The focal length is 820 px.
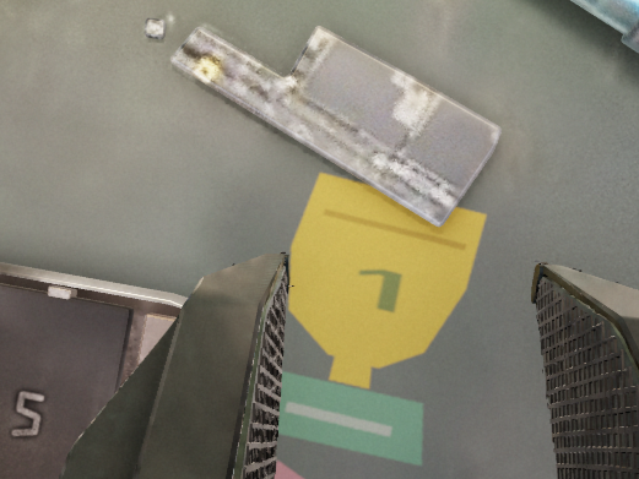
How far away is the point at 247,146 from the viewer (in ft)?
0.576

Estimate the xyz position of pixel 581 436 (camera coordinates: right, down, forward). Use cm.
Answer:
(2.6, 2.0, 8.3)

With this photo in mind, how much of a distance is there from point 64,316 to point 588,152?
11.5 centimetres

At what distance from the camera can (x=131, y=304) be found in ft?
0.568

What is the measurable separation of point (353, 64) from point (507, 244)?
5.0 cm

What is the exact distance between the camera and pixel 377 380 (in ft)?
0.568

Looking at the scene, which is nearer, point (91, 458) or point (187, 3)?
point (91, 458)

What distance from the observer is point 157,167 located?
0.176 m

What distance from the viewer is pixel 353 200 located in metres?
0.175

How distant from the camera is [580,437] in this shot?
83 mm

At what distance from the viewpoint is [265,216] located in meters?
0.175

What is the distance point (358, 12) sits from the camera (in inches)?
6.94

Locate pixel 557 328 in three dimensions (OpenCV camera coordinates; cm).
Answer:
(2.7, 1.0, 9.3)

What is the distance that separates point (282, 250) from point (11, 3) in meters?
0.081

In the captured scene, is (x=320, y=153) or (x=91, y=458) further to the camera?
(x=320, y=153)

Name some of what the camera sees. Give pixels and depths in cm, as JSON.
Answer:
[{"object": "phone logic board", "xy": [391, 140], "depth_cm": 17.2}]

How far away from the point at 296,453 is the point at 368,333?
3.0 cm
